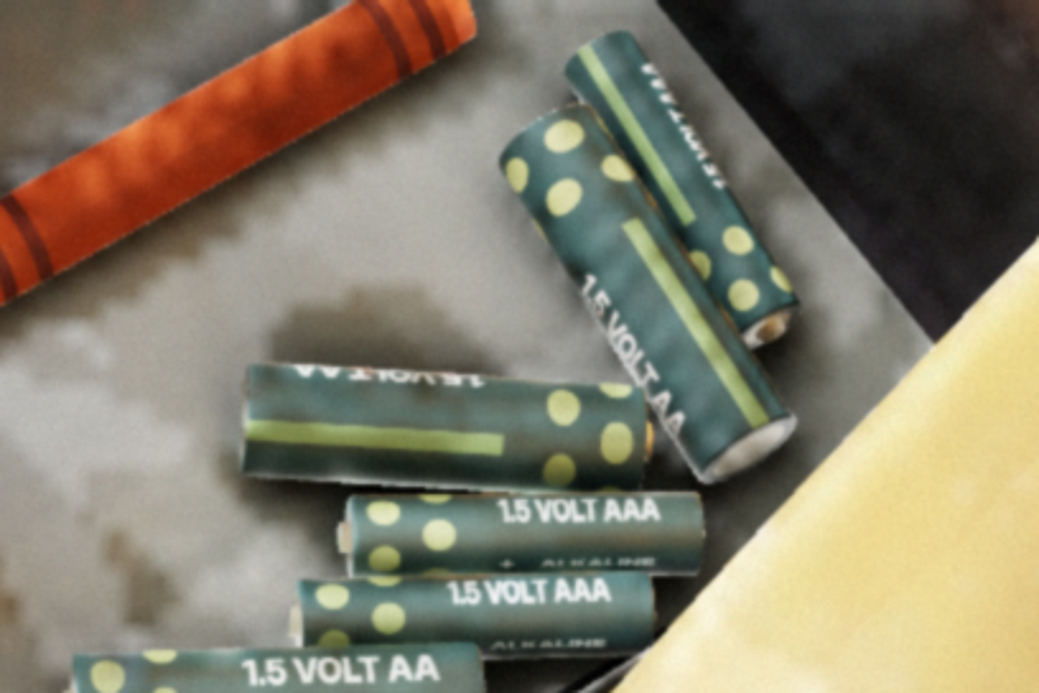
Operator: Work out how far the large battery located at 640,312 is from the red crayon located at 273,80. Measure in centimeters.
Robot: I get 5.6 centimetres.
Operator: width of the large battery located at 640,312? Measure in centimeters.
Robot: About 1.4 centimetres across.
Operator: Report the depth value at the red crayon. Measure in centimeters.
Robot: Somewhere near 84.1 centimetres.
